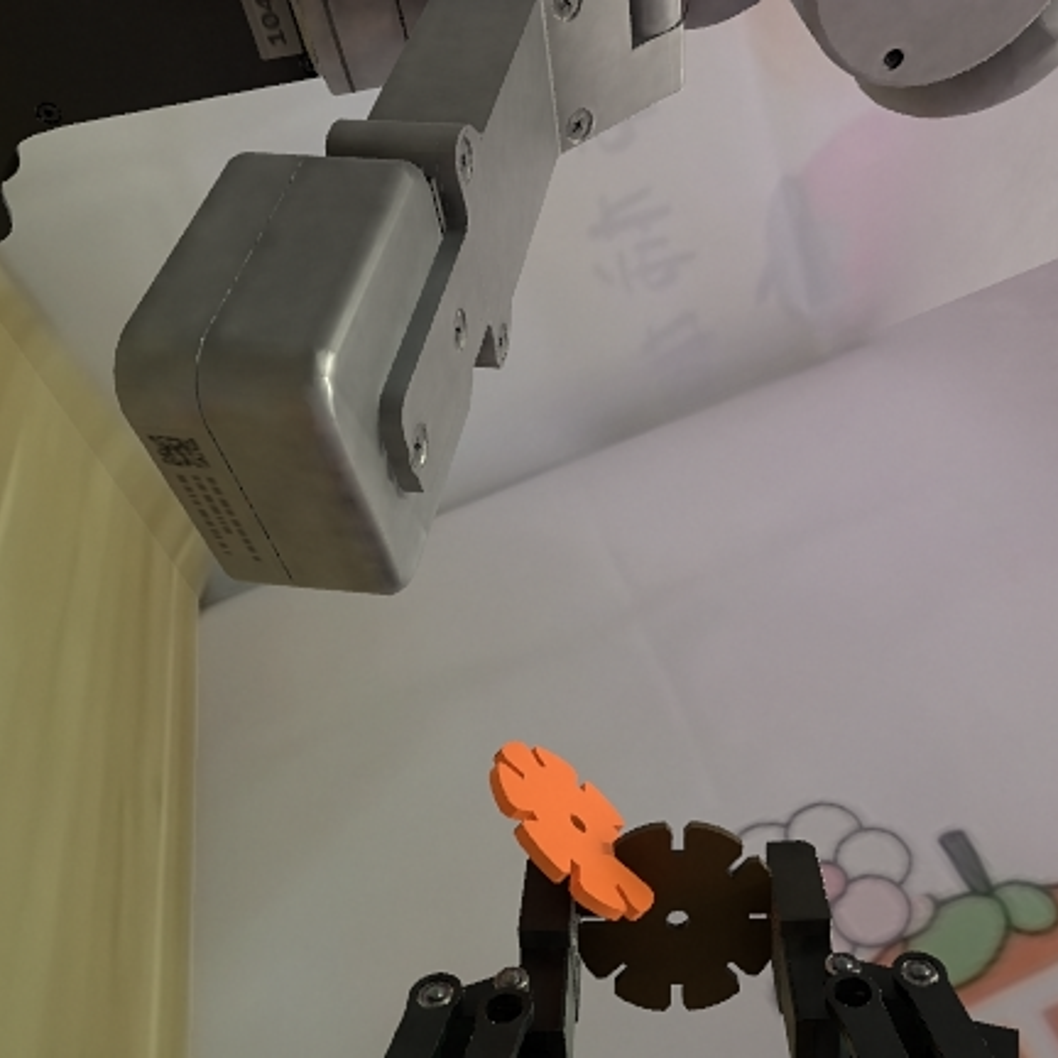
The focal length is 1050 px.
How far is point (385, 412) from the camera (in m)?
0.119
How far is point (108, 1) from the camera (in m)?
0.194
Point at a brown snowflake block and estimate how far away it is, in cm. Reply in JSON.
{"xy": [699, 951], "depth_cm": 16.5}
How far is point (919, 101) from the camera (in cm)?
24.5
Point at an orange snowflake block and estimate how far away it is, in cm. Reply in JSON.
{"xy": [517, 777], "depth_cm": 15.7}
